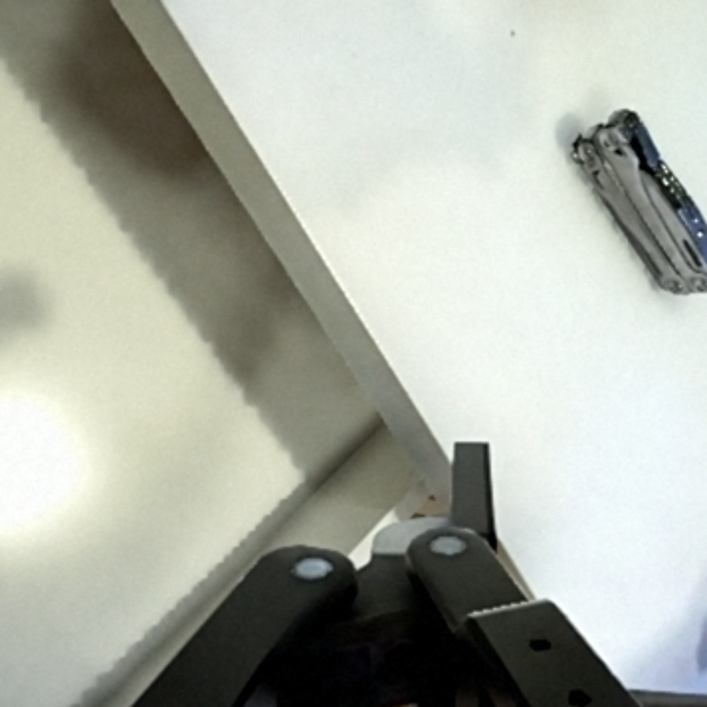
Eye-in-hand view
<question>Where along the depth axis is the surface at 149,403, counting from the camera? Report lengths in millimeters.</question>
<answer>That's 425 mm.</answer>
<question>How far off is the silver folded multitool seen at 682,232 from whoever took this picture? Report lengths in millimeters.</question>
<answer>The camera is 359 mm from the silver folded multitool seen at 682,232.</answer>
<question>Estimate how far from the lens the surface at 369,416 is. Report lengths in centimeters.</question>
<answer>The depth is 48.9 cm.</answer>
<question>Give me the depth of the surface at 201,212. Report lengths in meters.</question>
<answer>That's 0.438 m.</answer>
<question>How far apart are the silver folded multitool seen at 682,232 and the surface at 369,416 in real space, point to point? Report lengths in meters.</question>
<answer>0.206 m</answer>
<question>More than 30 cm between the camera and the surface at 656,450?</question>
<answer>Yes.</answer>
